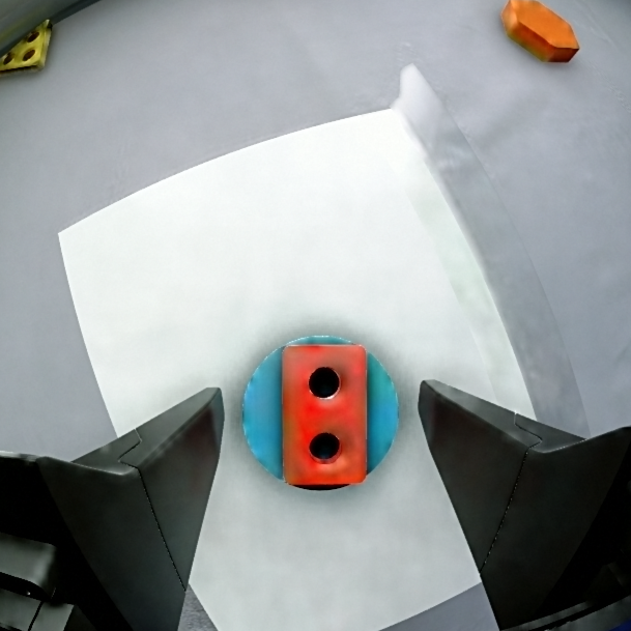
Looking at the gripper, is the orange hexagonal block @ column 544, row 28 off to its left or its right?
right

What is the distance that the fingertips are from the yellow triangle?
It measures 0.270 meters.

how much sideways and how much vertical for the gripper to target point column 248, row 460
Shift 0.026 meters left and 0.032 meters down.

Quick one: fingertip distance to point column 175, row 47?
My estimate: 0.189 meters.

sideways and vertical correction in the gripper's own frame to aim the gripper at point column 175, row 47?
It's 0.069 meters left and 0.147 meters up in the gripper's frame.

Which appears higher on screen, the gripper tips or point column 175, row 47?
In the photo, point column 175, row 47 appears higher than the gripper tips.

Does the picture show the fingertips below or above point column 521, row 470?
In the picture, the fingertips are above point column 521, row 470.

